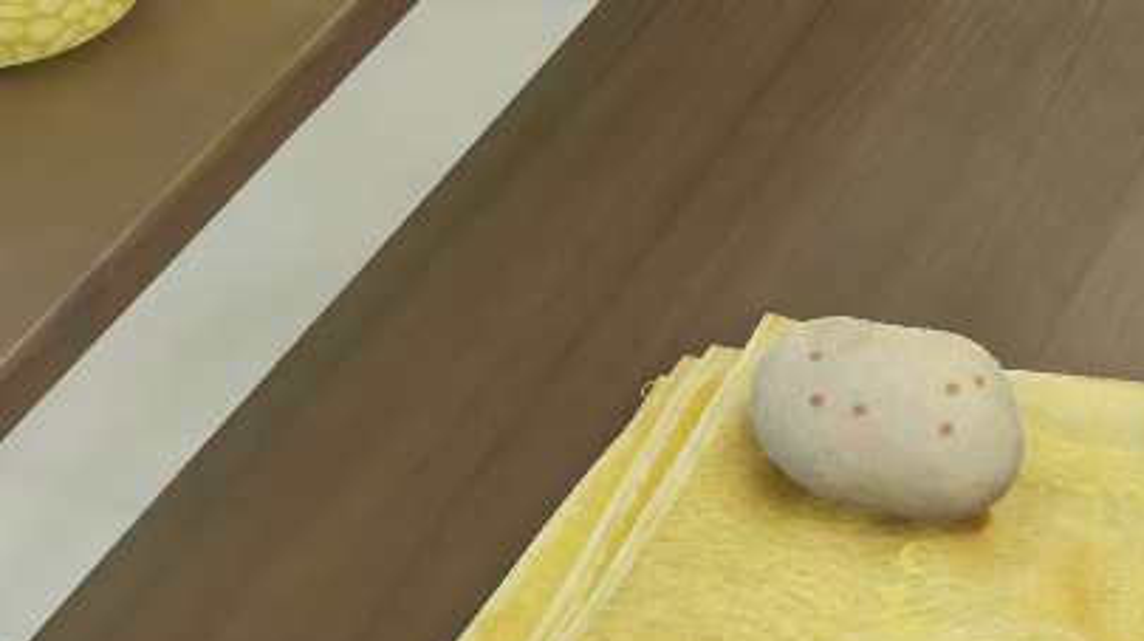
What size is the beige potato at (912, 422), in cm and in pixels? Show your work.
True size ≈ 6.1 cm
Edge pixels: (748, 398), (1024, 439)
Size in pixels = √((1024 - 748)² + (439 - 398)²) = 279 px
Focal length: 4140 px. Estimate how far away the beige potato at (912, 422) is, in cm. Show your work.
Distance from the camera = focal length · true size / size in pixels = 4140 · 6.1 / 279 = 90.5 cm
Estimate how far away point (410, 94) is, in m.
2.315
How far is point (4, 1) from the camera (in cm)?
82.4
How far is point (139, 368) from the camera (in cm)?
212.6
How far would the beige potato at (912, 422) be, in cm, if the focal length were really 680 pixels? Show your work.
Distance from the camera = focal length · true size / size in pixels = 680 · 6.1 / 279 = 14.9 cm
